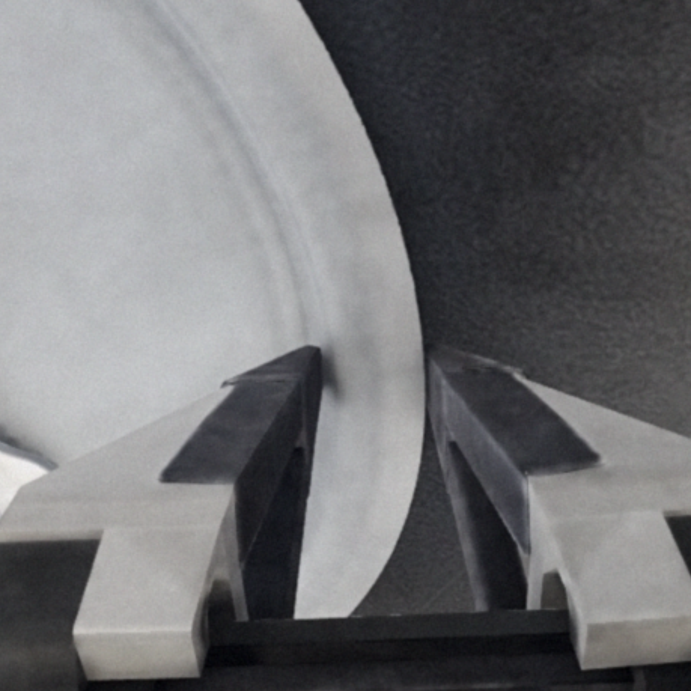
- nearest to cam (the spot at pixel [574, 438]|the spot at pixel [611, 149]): spot at pixel [574, 438]
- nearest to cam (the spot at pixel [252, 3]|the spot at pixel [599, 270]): spot at pixel [252, 3]
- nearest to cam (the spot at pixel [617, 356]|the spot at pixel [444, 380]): spot at pixel [444, 380]
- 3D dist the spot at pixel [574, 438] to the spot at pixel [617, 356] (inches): 3.3
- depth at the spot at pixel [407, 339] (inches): 5.9
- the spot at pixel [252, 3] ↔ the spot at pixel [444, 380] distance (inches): 2.6
